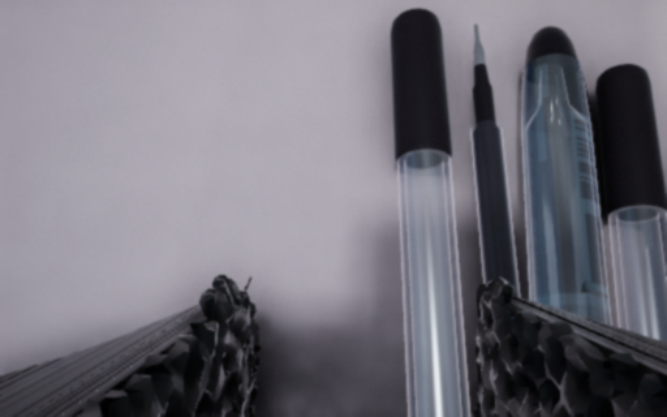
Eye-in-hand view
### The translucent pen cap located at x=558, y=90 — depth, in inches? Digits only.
3.9

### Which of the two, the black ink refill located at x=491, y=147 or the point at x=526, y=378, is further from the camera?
black ink refill located at x=491, y=147

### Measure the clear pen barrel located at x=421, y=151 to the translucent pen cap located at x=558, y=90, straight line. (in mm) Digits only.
27

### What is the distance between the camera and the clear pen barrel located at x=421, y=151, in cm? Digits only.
9.4

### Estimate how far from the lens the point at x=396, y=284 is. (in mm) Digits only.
96

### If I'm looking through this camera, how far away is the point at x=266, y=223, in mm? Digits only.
96

